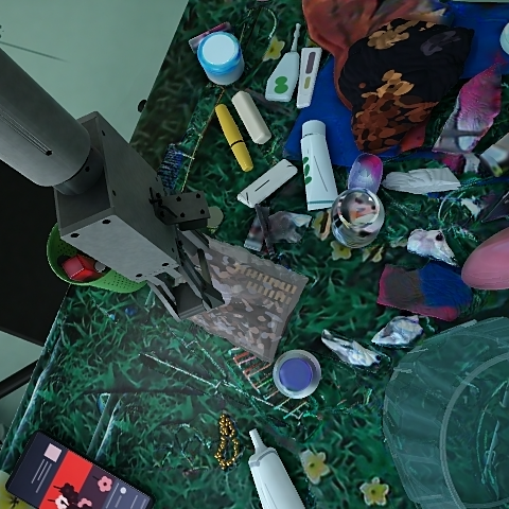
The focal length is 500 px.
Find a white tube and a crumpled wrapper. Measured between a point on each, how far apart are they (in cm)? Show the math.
White tube: pixel (268, 486), depth ≈ 53.0 cm
Crumpled wrapper: pixel (413, 333), depth ≈ 56.5 cm
Difference across the image ≈ 22.4 cm
Depth difference = 56.5 - 53.0 = 3.5 cm
Straight-line distance = √(difference across the image² + depth difference²) = √(22.4² + 3.5²) = 22.7 cm
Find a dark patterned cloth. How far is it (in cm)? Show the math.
Position in the image: (390, 58)
Opposite edges: (351, 119), (445, 24)
Apparent size = √((445 - 351)² + (119 - 24)²) = 134 px
Actual size ≈ 16.3 cm
Depth = focal length × actual size / apparent size = 500 × 16.3 / 134 = 60.8 cm
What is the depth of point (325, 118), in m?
0.629
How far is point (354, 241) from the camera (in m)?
0.558
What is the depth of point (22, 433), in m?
0.594
